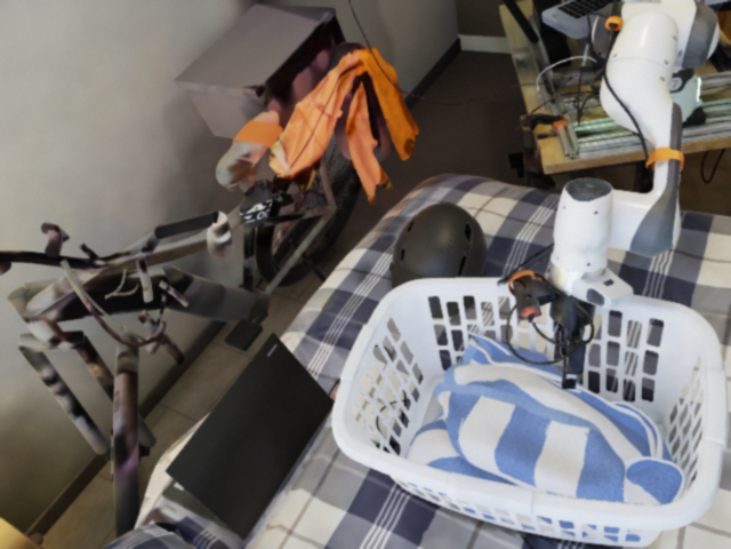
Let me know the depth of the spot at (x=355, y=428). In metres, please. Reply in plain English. The distance between the lens and the spot at (x=355, y=428) is 1.13 m.
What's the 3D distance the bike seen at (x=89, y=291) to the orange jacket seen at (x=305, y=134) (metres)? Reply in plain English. distance from the bike seen at (x=89, y=291) to the orange jacket seen at (x=305, y=134) is roughly 0.73 m
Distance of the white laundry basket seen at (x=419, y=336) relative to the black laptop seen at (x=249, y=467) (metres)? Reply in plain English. The white laundry basket seen at (x=419, y=336) lies at a distance from the black laptop seen at (x=249, y=467) of about 0.42 m.
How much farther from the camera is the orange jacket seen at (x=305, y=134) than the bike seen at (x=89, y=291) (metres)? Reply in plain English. The additional distance from the camera to the orange jacket seen at (x=305, y=134), beyond the bike seen at (x=89, y=291), is 0.27 m.
